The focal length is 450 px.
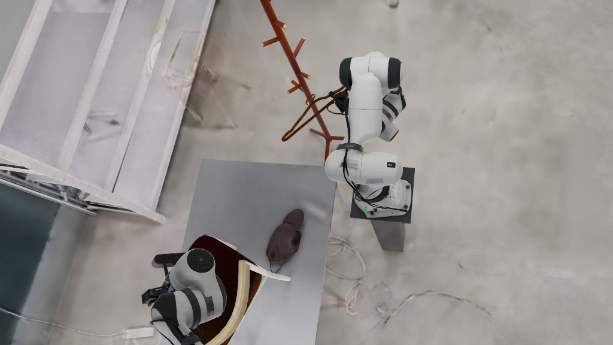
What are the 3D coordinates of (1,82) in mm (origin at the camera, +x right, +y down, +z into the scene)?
(-1314, -388, 1947)

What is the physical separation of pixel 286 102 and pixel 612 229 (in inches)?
86.55

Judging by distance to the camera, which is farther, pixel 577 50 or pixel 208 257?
pixel 577 50

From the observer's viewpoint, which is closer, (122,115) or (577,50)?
(122,115)

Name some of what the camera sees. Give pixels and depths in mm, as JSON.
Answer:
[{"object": "brown wooden coat rack", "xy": [301, 75], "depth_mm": 2114}, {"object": "dark baseball cap", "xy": [285, 236], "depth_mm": 2193}, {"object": "brown clothes hanger", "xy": [303, 115], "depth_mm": 2053}, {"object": "white power strip", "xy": [152, 329], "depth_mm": 2968}]

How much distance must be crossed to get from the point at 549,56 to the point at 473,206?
1146mm

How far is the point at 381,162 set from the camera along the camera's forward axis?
143.7 cm

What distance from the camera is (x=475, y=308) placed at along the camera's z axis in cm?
261.2

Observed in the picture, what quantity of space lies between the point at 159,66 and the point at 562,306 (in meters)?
3.116

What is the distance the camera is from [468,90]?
3.036 m

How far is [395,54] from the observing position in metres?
3.241

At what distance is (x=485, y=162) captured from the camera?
2862 millimetres

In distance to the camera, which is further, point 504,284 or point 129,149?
point 129,149

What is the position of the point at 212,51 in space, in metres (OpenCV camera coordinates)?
(-0.748, -0.968, 3.609)

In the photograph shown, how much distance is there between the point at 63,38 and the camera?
2550 mm

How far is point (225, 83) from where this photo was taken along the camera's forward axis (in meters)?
3.485

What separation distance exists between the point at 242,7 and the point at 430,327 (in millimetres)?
2774

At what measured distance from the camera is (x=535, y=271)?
2604mm
